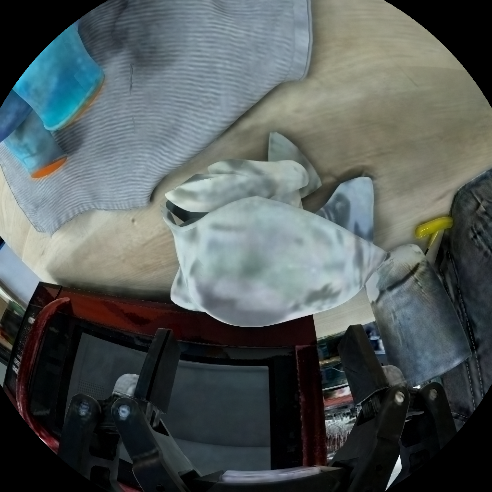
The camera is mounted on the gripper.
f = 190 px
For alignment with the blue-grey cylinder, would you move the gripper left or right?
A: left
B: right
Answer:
B
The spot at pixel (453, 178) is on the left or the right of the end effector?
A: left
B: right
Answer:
B
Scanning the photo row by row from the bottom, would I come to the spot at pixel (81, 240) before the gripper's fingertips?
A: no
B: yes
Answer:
A
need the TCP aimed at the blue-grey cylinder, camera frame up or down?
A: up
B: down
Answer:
B
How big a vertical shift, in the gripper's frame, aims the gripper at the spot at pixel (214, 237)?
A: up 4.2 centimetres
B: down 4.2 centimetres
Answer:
A
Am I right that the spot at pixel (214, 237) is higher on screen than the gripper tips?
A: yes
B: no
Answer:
A
